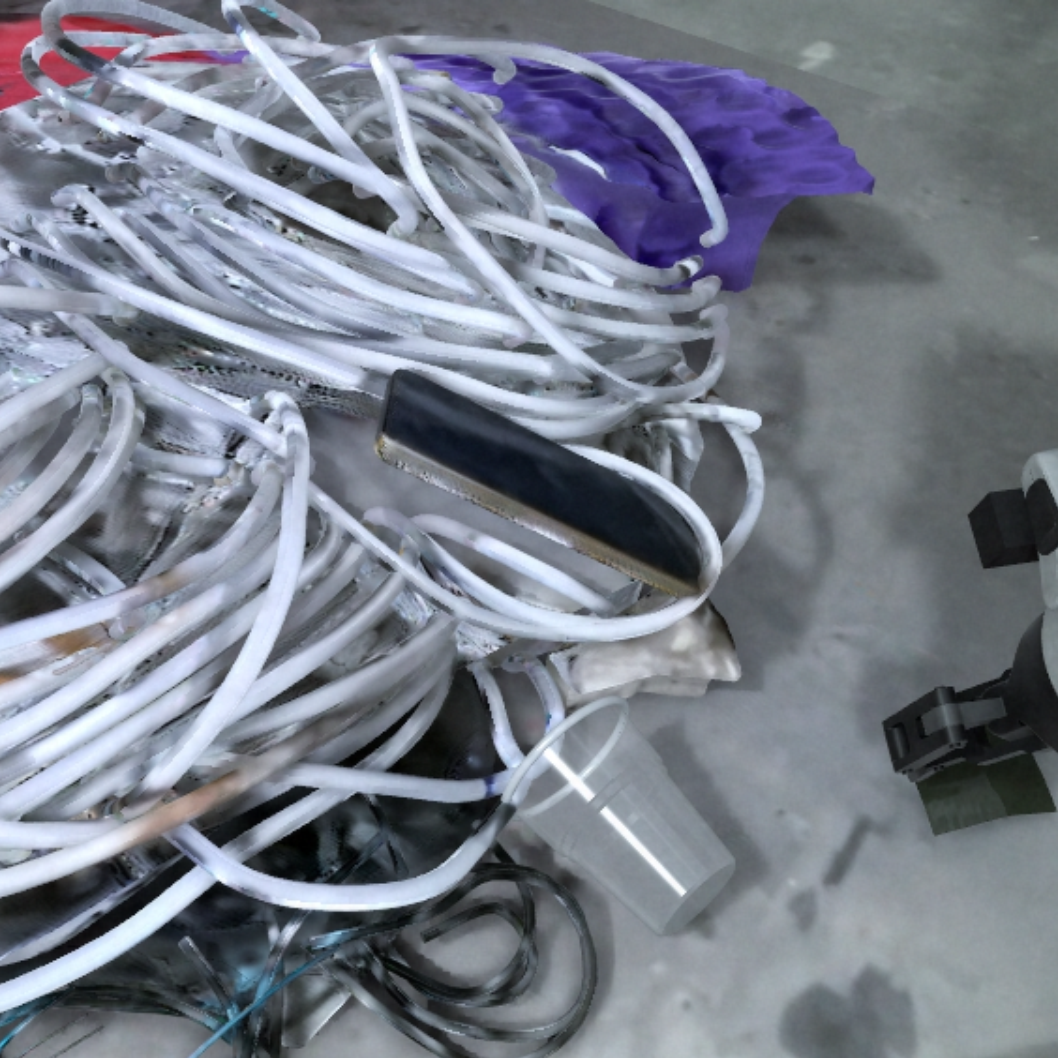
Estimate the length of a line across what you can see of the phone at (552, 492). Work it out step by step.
True size ≈ 17.1 cm
Edge pixels: (380, 408), (701, 566)
Size in the image = √((701 − 380)² + (566 − 408)²) = 358 px
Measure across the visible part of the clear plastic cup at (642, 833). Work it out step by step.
True size ≈ 11.1 cm
Edge pixels: (544, 735), (710, 902)
Size in the image = √((710 − 544)² + (902 − 735)²) = 235 px
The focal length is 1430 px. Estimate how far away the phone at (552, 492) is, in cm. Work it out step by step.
Depth = focal length × true size / size in the image = 1430 × 17.1 / 358 = 68.3 cm
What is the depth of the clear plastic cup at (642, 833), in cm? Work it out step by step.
Depth = focal length × true size / size in the image = 1430 × 11.1 / 235 = 67.5 cm
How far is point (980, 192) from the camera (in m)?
1.180
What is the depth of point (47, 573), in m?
0.685
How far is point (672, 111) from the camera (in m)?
0.922
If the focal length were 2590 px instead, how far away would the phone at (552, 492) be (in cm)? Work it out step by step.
Depth = focal length × true size / size in the image = 2590 × 17.1 / 358 = 123.7 cm
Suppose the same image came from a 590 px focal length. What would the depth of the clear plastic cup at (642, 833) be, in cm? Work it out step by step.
Depth = focal length × true size / size in the image = 590 × 11.1 / 235 = 27.9 cm
